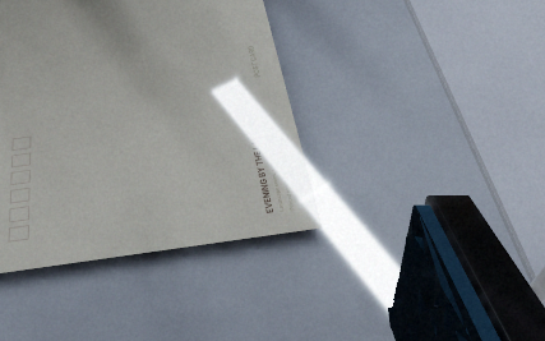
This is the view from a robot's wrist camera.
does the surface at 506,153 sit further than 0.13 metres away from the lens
Yes
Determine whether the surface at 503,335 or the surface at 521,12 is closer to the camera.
The surface at 503,335 is nearer.
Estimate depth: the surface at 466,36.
The depth is 0.331 metres.
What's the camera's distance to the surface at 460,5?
0.343 metres from the camera.
